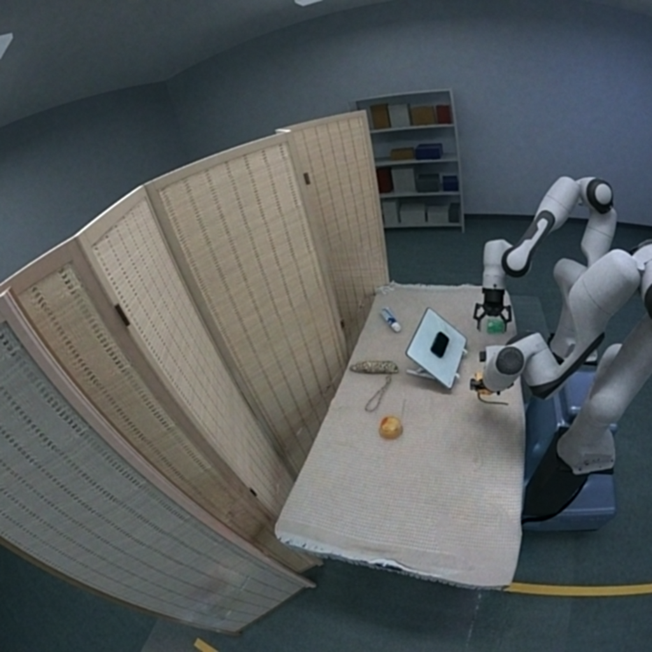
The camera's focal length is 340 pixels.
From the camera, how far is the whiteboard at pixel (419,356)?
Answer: about 117.0 centimetres
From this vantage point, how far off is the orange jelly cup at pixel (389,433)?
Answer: about 106.4 centimetres
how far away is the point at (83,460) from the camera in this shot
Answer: about 43.5 centimetres
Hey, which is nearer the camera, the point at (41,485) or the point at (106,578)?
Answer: the point at (41,485)
